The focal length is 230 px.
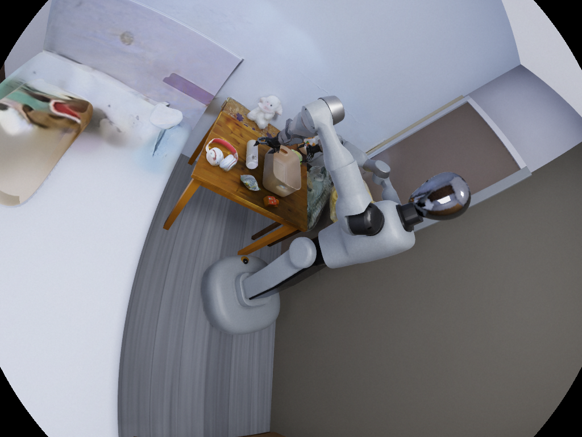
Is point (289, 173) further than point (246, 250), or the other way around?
point (246, 250)

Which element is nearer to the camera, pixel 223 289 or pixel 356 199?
pixel 356 199

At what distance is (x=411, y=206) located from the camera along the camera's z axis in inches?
29.13

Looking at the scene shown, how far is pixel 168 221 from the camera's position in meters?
1.355

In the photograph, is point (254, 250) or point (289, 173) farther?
point (254, 250)

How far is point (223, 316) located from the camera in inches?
49.67

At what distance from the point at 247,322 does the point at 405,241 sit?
1.102 m

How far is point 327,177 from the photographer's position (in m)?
1.756

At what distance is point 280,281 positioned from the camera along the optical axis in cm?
112.3

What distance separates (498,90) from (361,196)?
1527 mm

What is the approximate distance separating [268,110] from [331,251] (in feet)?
3.254

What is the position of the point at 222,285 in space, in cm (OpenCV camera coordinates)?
(-43.4, 42.3, 133.8)

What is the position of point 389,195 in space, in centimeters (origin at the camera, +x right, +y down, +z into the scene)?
(50.4, -11.8, 107.1)

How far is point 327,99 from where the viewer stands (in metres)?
0.556

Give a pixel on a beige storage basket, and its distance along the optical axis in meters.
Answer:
(283, 171), 1.421 meters

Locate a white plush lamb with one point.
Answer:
(267,106)

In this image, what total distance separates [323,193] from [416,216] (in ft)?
3.480

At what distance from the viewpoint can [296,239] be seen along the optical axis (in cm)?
101.6

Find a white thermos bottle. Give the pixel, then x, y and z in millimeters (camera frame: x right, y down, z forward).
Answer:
[250, 156], at (-222, -339, 1182)

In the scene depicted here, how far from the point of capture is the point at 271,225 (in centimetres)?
179.2
